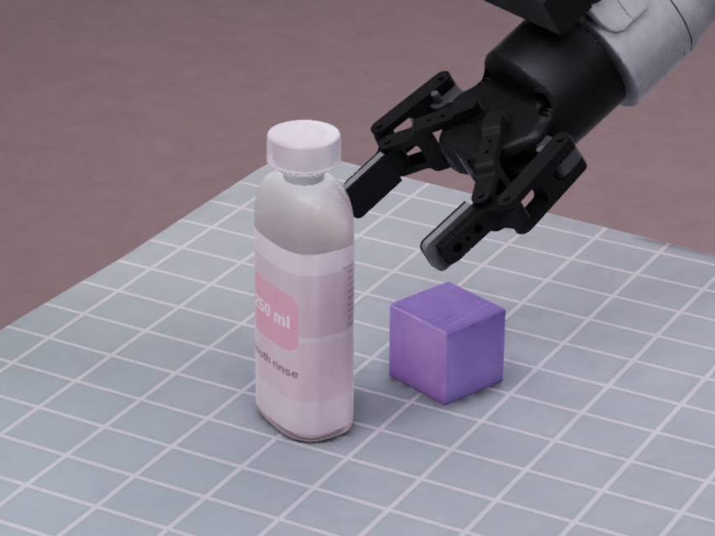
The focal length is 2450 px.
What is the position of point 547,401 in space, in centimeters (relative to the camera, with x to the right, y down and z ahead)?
(11.4, 8.0, 146.7)

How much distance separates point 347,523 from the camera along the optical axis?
1.34 meters

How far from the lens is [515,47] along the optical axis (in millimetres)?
1421

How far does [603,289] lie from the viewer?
160.6 cm

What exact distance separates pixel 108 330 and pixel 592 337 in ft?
1.00

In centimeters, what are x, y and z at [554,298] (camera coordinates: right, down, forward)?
(12.8, 2.0, 159.4)

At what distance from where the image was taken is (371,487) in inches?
54.09

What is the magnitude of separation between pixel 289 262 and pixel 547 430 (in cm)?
19.0

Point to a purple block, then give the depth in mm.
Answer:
(434, 339), 1449 mm

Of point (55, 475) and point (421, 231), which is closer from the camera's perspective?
point (55, 475)

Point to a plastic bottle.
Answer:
[315,221]

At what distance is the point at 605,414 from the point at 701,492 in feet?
0.33

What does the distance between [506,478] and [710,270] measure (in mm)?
315

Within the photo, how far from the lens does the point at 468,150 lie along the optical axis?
4.660 ft

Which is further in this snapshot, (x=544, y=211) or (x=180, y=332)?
(x=180, y=332)

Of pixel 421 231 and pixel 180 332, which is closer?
pixel 180 332

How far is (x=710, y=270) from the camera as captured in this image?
64.28 inches

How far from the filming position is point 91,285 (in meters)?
1.61

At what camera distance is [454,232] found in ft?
4.53
